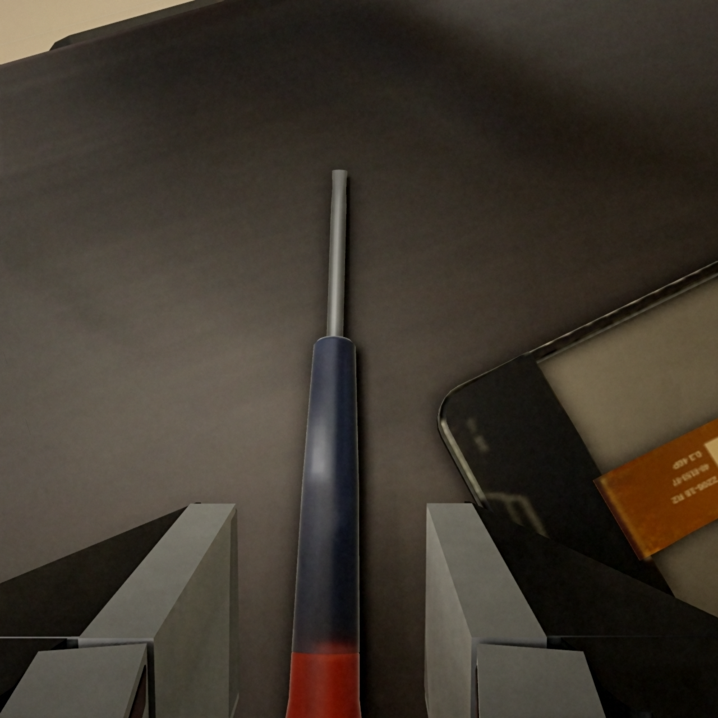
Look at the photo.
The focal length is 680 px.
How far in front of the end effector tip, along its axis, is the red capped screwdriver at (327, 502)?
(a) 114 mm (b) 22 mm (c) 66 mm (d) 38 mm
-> (d) 38 mm
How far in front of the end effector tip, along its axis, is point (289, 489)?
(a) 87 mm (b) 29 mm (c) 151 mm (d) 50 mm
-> (d) 50 mm
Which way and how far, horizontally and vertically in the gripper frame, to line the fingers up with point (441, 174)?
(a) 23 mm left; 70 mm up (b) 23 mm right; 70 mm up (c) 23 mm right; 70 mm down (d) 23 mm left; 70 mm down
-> (b) 23 mm right; 70 mm up
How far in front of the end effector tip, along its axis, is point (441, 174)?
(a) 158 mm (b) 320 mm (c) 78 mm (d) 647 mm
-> (c) 78 mm
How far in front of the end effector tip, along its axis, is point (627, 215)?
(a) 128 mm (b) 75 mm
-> (b) 75 mm
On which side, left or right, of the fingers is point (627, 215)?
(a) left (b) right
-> (b) right
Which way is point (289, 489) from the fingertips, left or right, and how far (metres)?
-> 0.011 m left
